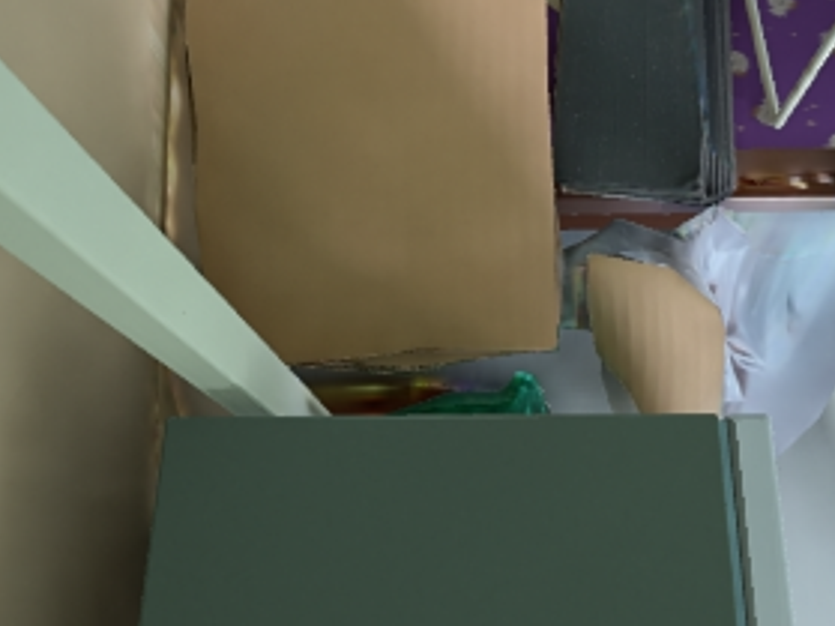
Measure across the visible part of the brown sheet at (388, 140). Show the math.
True size ≈ 40.5 cm
Endpoints: (198, 148), (550, 134)
Apparent size = √((550 - 198)² + (148 - 134)²) = 352 px
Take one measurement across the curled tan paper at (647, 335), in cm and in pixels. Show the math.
True size ≈ 16.2 cm
Endpoints: (593, 335), (724, 335)
Apparent size = 724 - 593 = 131 px
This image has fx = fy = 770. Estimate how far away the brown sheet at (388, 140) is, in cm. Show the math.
Distance = focal length · true size / apparent size = 770 · 40.5 / 352 = 88.6 cm
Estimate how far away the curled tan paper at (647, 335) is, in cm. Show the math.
Distance = focal length · true size / apparent size = 770 · 16.2 / 131 = 95.2 cm
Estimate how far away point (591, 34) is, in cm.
102.6
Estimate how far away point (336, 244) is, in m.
0.87
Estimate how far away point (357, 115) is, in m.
0.92
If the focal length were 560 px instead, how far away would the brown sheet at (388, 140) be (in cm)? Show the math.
Distance = focal length · true size / apparent size = 560 · 40.5 / 352 = 64.4 cm
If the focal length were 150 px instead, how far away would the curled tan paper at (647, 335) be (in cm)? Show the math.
Distance = focal length · true size / apparent size = 150 · 16.2 / 131 = 18.5 cm
